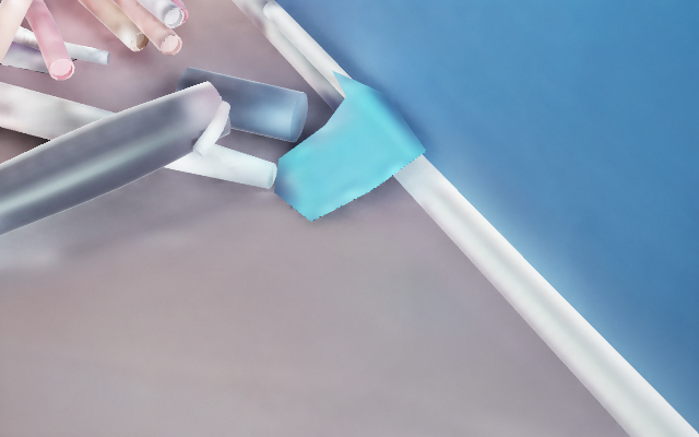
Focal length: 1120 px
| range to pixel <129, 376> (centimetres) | 22.6 |
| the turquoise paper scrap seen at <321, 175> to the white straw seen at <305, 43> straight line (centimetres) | 4.7 |
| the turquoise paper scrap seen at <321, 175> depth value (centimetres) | 26.7 |
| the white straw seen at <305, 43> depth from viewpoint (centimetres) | 29.8 |
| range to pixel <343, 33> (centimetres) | 29.1 |
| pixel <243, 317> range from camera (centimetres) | 23.9 |
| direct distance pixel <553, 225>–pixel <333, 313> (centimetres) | 5.0 |
